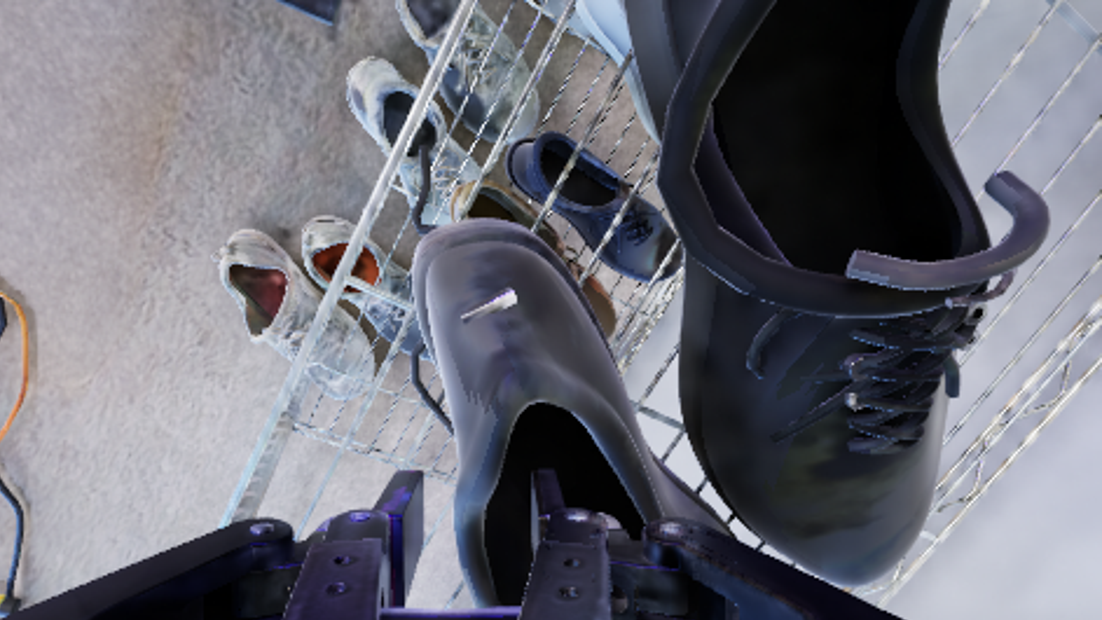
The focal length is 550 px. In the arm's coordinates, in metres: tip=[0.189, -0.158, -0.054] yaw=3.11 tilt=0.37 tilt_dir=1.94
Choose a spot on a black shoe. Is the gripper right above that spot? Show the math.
Black shoe: at (859, 157)
Going straight down, the gripper lands at: (476, 500)
Gap right in the image ≈ 0.147 m
Gap up in the image ≈ 0.093 m
Image right, in the arm's axes = (cos(yaw), sin(yaw)) = (cos(3.11), sin(3.11)) = (-1.000, 0.032)
Image up, in the arm's axes = (-sin(yaw), cos(yaw)) = (-0.032, -1.000)
Move = gap right · image right + gap up · image up = 0.147 · (-1.000, 0.032) + 0.093 · (-0.032, -1.000) = (-0.150, -0.088) m
New position = tip + move = (0.189, -0.158) + (-0.150, -0.088) = (0.039, -0.246) m
Distance to move = √((-0.150)² + (-0.088)²) = 0.174 m
Lined up (within 0.02 m)? 0.174 ≥ 0.02, so no
